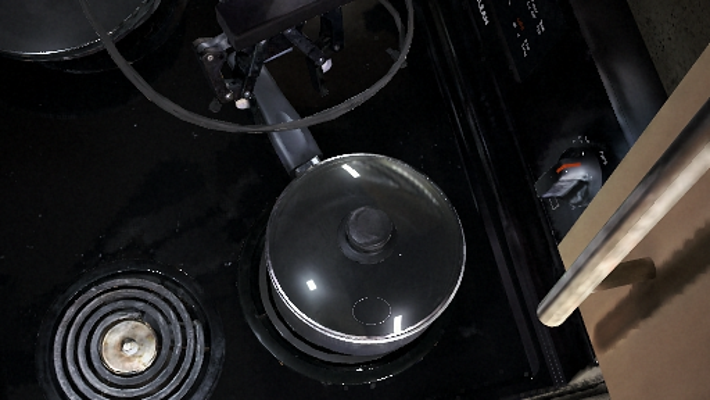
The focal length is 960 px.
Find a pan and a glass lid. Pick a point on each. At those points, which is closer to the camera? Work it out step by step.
Pan: at (85, 52), depth ≈ 102.5 cm
Glass lid: at (384, 222), depth ≈ 88.5 cm
Comparison: 88.5 < 102.5
Answer: glass lid
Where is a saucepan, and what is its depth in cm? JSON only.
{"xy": [323, 338], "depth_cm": 92.3}
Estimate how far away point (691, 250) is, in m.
0.337
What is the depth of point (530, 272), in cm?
101.2
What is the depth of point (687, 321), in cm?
35.0
